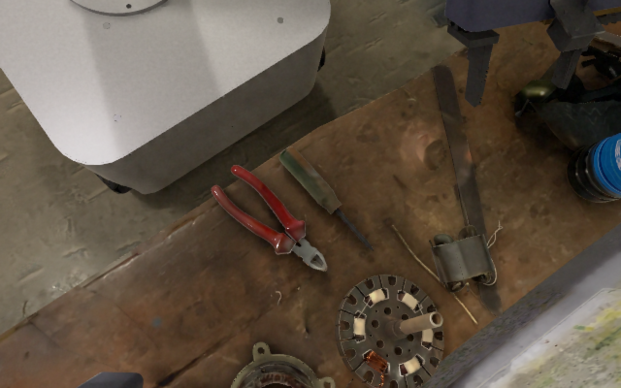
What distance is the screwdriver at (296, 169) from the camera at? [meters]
~0.527 meters.
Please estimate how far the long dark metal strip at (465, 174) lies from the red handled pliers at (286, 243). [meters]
~0.258 meters.
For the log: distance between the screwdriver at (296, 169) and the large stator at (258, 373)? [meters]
~0.240 meters.
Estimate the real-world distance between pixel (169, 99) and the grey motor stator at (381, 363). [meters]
~0.534 meters.
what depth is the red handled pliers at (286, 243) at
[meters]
~0.508 meters.
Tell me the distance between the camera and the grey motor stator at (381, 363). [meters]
~0.469 meters.
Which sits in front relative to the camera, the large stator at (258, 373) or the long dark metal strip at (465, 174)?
The large stator.
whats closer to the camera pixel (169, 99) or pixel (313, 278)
Pixel (313, 278).
